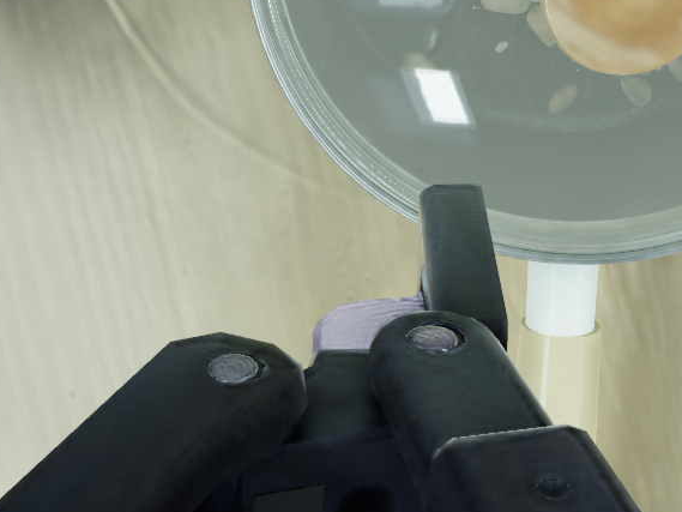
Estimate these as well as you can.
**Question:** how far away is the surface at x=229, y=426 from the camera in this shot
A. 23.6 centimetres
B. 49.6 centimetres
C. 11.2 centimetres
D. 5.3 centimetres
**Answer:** C. 11.2 centimetres

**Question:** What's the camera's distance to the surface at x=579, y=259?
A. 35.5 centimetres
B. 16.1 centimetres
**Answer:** A. 35.5 centimetres

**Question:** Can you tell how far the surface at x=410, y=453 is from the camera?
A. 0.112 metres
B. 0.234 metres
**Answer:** A. 0.112 metres

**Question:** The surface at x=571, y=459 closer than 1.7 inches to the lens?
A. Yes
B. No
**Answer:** B. No

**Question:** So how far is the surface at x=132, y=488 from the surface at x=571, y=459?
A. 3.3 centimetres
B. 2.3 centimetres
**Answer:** A. 3.3 centimetres

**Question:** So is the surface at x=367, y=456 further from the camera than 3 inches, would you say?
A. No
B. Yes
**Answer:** B. Yes

